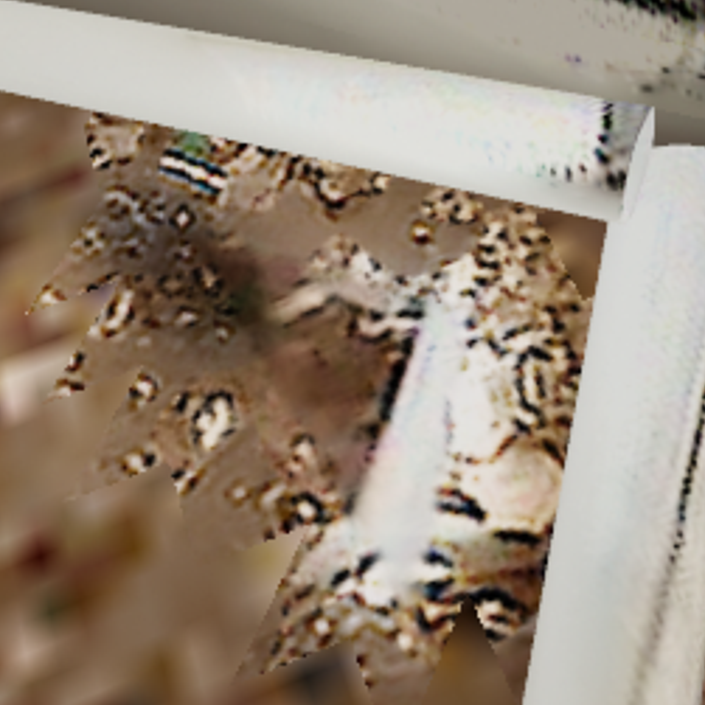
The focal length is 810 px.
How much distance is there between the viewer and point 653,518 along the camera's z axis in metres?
0.139

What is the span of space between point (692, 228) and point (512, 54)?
0.180 ft

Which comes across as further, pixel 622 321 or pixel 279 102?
pixel 279 102

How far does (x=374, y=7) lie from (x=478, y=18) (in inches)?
0.95

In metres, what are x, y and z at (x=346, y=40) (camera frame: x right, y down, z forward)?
(-0.001, -0.072, 0.188)

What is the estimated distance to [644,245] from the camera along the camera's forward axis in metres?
0.156

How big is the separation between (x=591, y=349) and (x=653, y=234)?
0.086ft

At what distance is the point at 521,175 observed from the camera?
0.507 ft

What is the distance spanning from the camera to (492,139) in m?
0.154

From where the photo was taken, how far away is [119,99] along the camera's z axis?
200mm

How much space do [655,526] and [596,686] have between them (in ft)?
0.094

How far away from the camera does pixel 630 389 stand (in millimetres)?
148

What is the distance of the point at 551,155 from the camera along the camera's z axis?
0.150 meters

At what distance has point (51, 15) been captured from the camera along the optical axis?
0.682ft

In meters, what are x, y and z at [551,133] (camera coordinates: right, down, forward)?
(0.038, -0.042, 0.149)
